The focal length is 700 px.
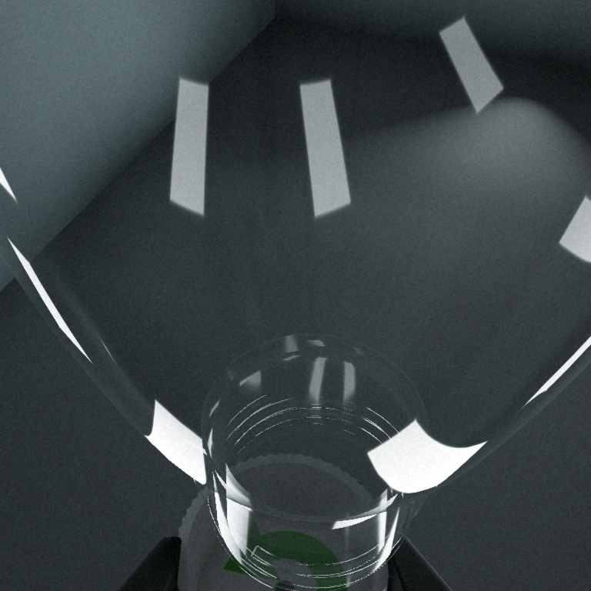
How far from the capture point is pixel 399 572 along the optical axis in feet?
0.298

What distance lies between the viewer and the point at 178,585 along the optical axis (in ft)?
0.321

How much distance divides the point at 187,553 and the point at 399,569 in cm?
3.1

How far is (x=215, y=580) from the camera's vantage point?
0.113m

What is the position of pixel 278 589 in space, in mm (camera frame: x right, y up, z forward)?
(-3, -47, 112)

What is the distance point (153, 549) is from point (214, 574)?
19 millimetres

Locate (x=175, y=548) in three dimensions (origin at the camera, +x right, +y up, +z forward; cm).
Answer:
(-1.7, -3.6, 9.9)

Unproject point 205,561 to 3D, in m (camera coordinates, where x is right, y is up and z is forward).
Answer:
(-0.015, -0.044, 0.116)

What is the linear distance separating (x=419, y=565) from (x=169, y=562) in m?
0.033

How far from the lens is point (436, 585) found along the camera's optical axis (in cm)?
8.7

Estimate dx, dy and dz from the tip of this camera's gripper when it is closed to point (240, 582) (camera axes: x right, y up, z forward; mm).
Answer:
(-7, -5, 5)

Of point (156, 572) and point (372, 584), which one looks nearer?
point (156, 572)

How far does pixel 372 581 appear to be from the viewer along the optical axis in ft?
0.366

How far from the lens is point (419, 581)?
8.8cm

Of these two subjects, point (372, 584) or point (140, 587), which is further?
point (372, 584)

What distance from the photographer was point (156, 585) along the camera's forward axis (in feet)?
0.287

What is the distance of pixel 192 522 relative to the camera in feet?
0.343

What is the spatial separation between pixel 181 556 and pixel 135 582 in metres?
0.013

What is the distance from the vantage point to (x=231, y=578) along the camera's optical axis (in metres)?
0.114

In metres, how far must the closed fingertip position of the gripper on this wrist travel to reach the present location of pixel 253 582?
0.009

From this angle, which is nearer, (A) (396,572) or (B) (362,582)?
(A) (396,572)

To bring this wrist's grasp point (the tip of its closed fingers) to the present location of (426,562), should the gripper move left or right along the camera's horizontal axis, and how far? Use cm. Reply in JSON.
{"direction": "right", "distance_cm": 1.9}
